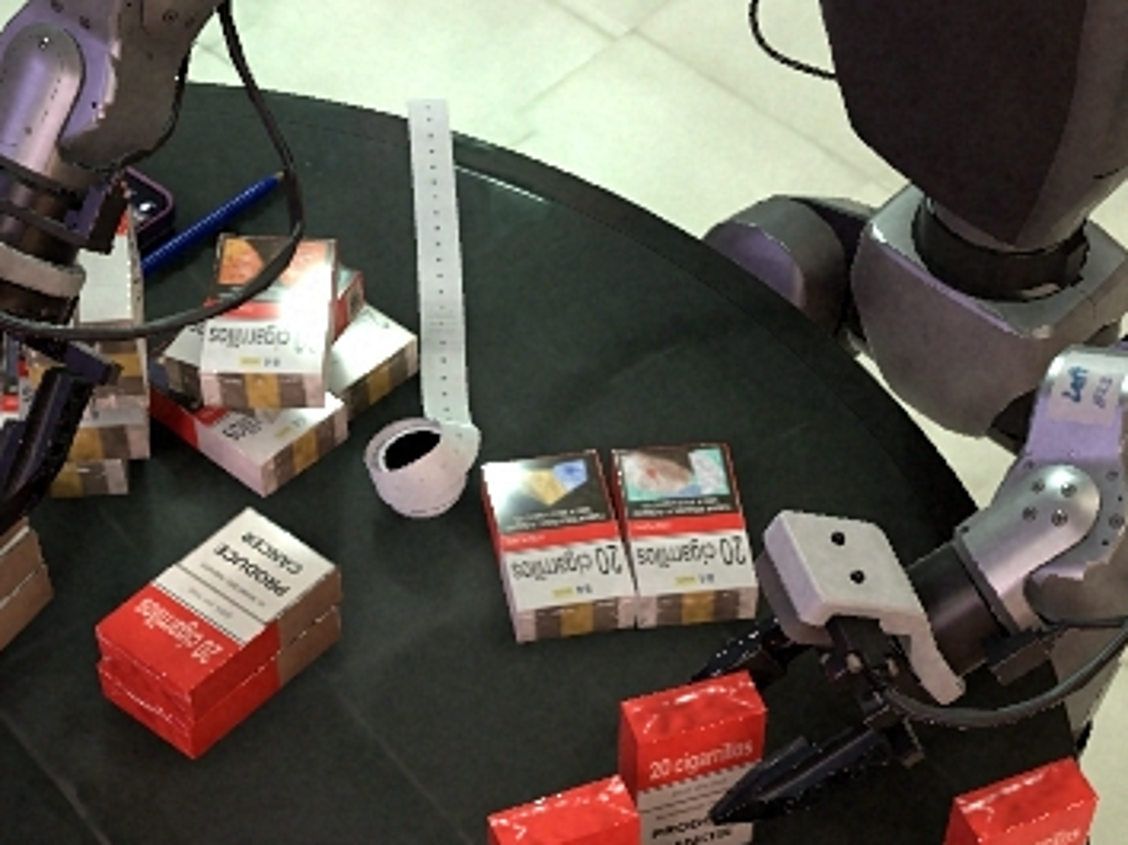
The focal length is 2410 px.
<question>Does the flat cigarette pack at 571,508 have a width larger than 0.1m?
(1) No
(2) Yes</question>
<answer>(1)</answer>
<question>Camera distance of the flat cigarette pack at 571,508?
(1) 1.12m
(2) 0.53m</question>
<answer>(1)</answer>
